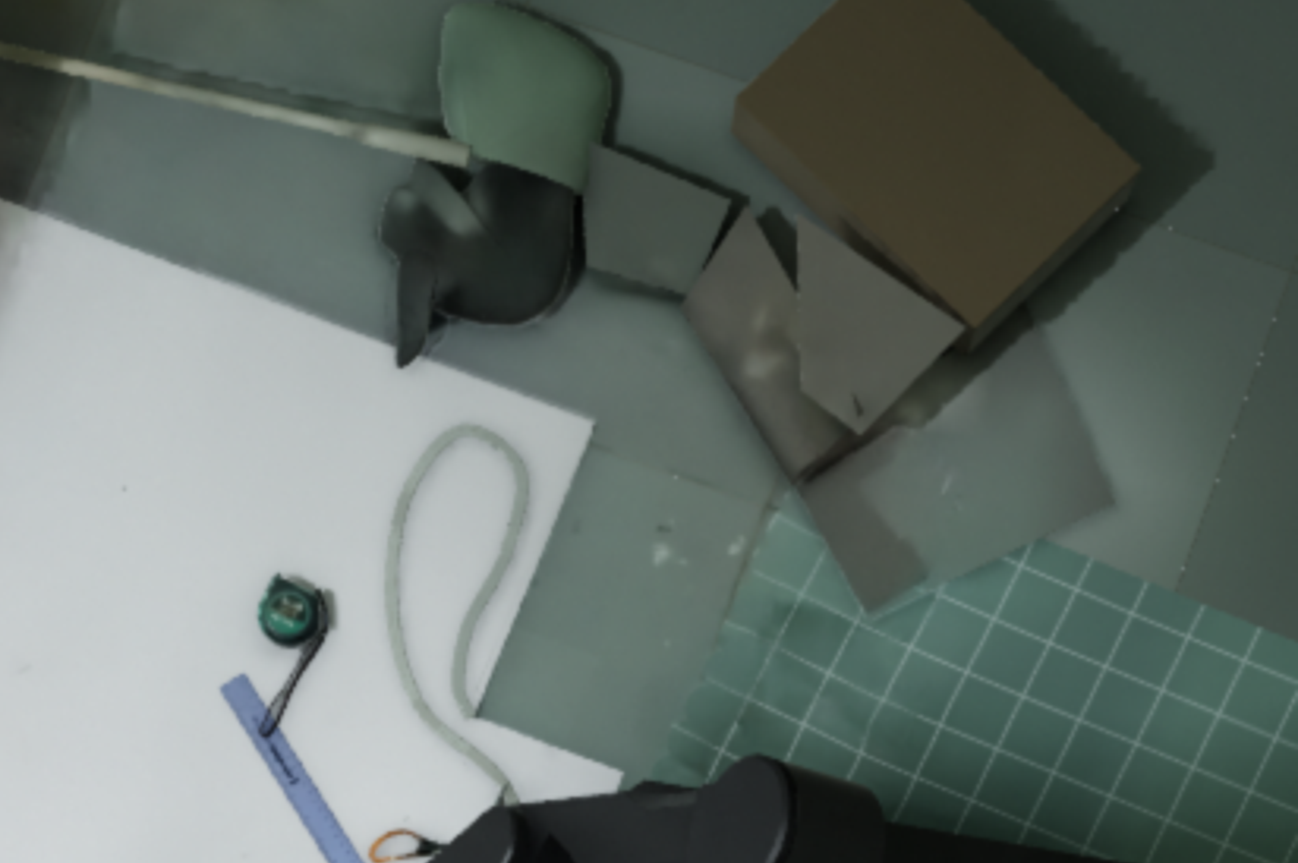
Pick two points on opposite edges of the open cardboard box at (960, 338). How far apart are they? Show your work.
True size ~ 54.0 cm
Endpoints: (754, 79), (1096, 509)
Size in pixels = sqrt((1096 - 754)**2 + (509 - 79)**2) = 549 px
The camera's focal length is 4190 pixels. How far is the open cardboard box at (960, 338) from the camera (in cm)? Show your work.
Depth = focal length * true size / size in pixels = 4190 * 54.0 / 549 = 412.1 cm
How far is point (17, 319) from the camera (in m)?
4.215
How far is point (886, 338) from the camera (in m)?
4.068
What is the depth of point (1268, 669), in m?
4.097
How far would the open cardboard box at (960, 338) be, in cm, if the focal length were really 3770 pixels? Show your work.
Depth = focal length * true size / size in pixels = 3770 * 54.0 / 549 = 370.8 cm
